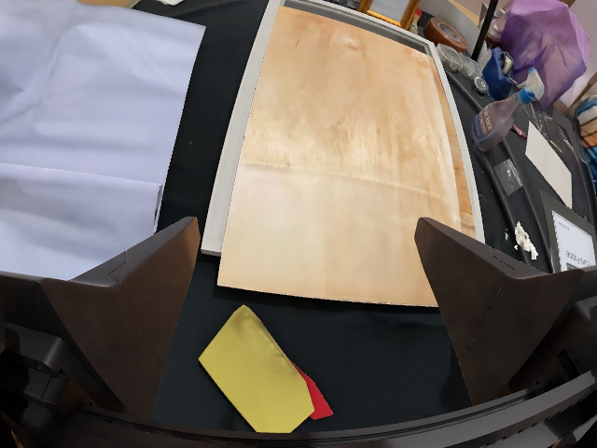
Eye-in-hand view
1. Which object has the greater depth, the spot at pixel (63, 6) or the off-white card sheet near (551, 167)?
off-white card sheet near (551, 167)
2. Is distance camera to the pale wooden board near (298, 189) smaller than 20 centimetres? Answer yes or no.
No
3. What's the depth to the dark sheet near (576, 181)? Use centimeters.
69.3
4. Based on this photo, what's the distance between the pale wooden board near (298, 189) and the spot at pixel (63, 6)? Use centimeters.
48.0
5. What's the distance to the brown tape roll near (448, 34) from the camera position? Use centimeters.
68.4
